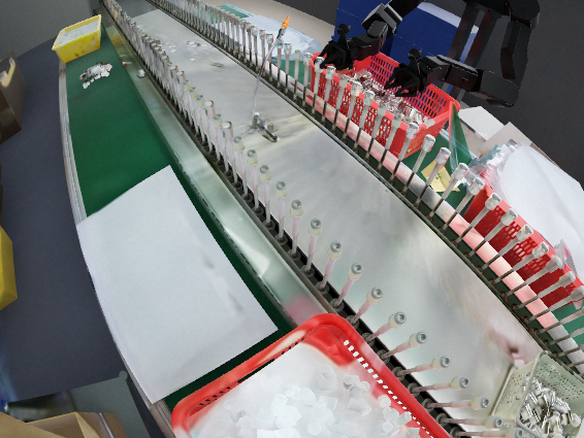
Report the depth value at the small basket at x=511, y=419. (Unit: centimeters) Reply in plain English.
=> The picture puts the small basket at x=511, y=419 at a depth of 39.1 cm.
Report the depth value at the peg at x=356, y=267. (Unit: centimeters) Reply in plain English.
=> The picture puts the peg at x=356, y=267 at a depth of 46.2 cm.
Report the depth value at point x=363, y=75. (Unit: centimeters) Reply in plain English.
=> The picture puts point x=363, y=75 at a depth of 113.6 cm.
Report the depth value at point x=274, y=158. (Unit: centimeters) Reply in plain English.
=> The picture puts point x=274, y=158 at a depth of 84.8 cm.
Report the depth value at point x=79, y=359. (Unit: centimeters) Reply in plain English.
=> The picture puts point x=79, y=359 at a depth of 112.8 cm.
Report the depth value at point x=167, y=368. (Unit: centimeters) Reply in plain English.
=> The picture puts point x=167, y=368 at a depth of 57.5 cm.
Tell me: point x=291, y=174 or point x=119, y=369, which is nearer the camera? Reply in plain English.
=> Between point x=119, y=369 and point x=291, y=174, the nearer to the camera turns out to be point x=291, y=174.
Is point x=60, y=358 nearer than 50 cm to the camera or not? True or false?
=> false
